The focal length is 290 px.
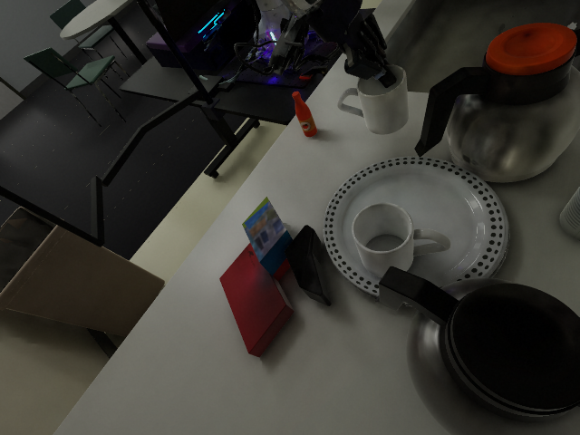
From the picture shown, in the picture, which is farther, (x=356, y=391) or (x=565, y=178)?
(x=565, y=178)

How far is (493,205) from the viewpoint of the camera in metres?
0.430

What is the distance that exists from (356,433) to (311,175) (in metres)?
0.443

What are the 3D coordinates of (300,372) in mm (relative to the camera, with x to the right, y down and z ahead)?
(15, 225, 427)

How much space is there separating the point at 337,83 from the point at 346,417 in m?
0.715

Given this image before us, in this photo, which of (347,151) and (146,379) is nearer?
(146,379)

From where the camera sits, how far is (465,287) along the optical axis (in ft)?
0.981

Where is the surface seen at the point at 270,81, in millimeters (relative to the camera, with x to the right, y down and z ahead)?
(-69, -480, 1037)

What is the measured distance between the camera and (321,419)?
0.388 meters

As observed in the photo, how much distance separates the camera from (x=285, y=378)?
430mm

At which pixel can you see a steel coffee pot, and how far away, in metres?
(529, 139), 0.386 metres

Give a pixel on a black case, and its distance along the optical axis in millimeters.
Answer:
[298, 252], 472 millimeters

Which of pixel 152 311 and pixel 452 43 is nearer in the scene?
pixel 152 311

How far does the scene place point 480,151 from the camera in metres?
0.430

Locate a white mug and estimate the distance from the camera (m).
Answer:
(384, 120), 0.496 m

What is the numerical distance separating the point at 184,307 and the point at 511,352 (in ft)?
1.654

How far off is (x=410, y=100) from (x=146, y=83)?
4.352ft

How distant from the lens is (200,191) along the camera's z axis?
2.072 meters

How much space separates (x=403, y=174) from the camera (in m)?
0.522

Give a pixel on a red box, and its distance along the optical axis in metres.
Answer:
[261,297], 0.469 metres

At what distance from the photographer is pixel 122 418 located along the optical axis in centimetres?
48.5
